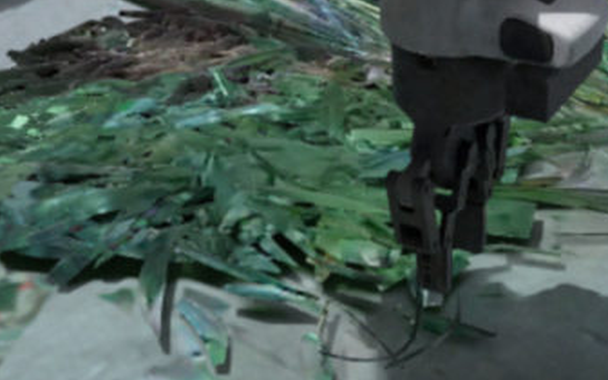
1. What's the depth to the spot at (161, 212), in inches? Answer in a sentence.
In this image, the depth of the spot at (161, 212) is roughly 39.4 in.
2. Could you check if the spot at (498, 60) is closer to the camera than 40 in? Answer yes or no.
Yes.
3. Where along the depth axis is the spot at (78, 127), counting from the camera, in inches? Answer in a sentence.
The distance from the camera to the spot at (78, 127) is 43.6 in.
4. What distance separates the spot at (42, 198) from the camera, in inches? Answer in a sentence.
The range from the camera to the spot at (42, 198) is 39.7 in.
5. The spot at (274, 203) is how far from the camera, in inches? Answer in a sentence.
The scene depth at the spot at (274, 203) is 38.7 in.
6. Are the camera and the spot at (361, 60) more than 26 in apart? Answer yes or no.
Yes.
7. Tell me how far it is between the spot at (274, 203) and the spot at (78, 127). In inches, please. Reply in plain English.
Straight-line distance, the spot at (274, 203) to the spot at (78, 127): 8.5 in.
8. What depth would a depth sensor at the camera report for the spot at (362, 118), in inches? Answer in a sentence.
Relative to the camera, the spot at (362, 118) sits at a depth of 43.8 in.
